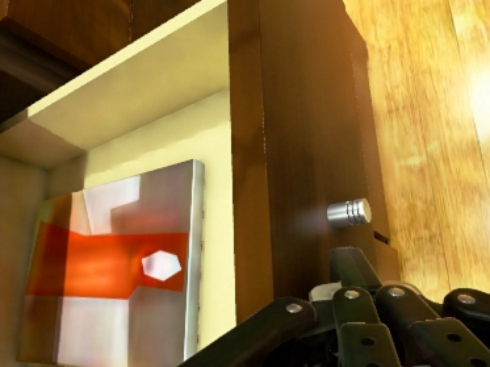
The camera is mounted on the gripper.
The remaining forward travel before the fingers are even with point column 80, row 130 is 23.5 cm.
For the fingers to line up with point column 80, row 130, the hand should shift 19.8 cm to the left.
